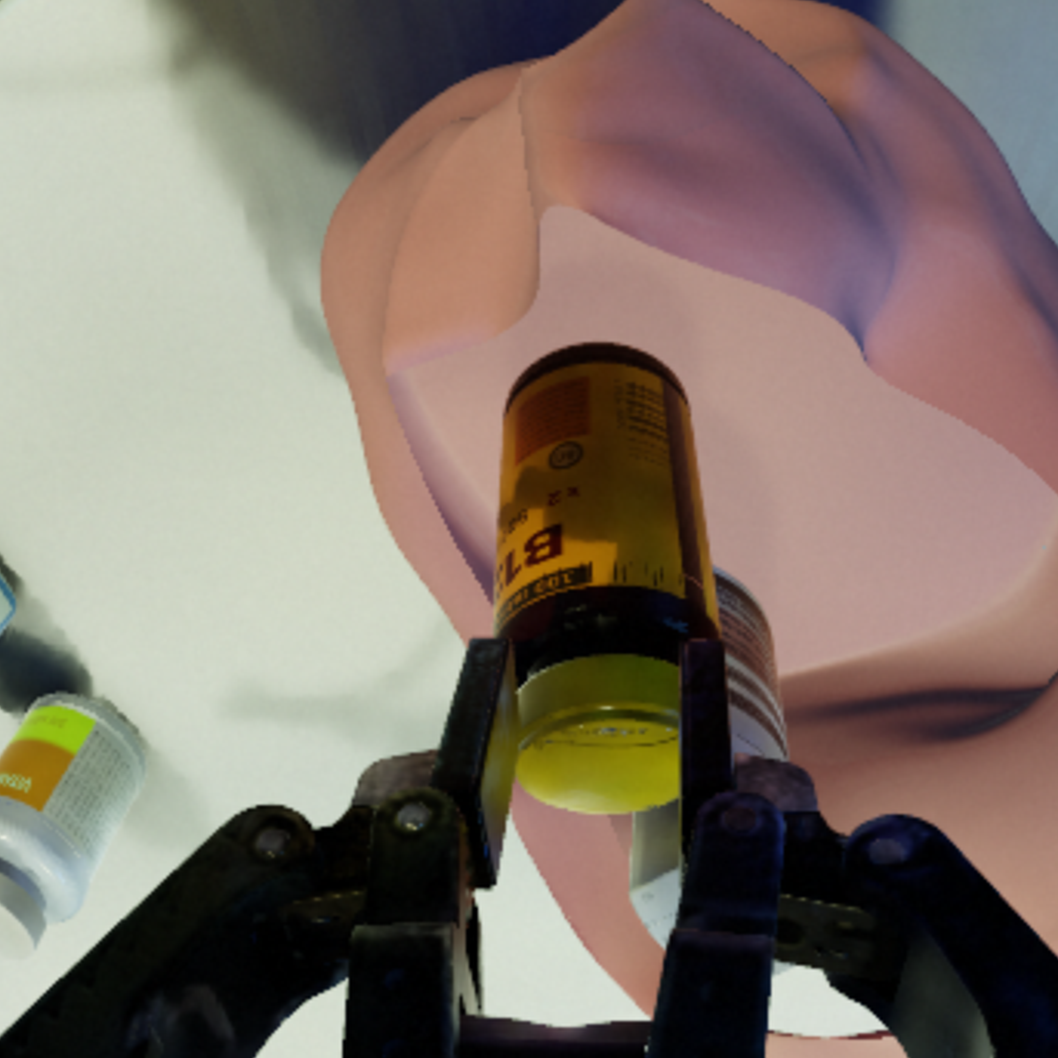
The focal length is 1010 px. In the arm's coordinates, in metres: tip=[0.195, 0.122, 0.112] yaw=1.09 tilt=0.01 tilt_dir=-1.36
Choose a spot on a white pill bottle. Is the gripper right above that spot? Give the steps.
White pill bottle: at (16, 828)
Where the gripper would land: (605, 593)
Gap right in the picture ≈ -0.199 m
Gap up in the picture ≈ -0.115 m
Picture right, in the arm's axes = (cos(yaw), sin(yaw)) = (cos(1.09), sin(1.09)) = (0.462, 0.887)
Picture up, in the arm's axes = (-sin(yaw), cos(yaw)) = (-0.887, 0.462)
Move = gap right * picture right + gap up * picture up = -0.199 * (0.462, 0.887) + (-0.115) * (-0.887, 0.462) = (0.010, -0.230) m
Goal = tip + move = (0.195, 0.122) + (0.010, -0.230) = (0.205, -0.108) m
Distance to move = sqrt(0.010^2 + (-0.230)^2) = 0.230 m
Lined up (within 0.02 m)? 0.230 >= 0.02, so no
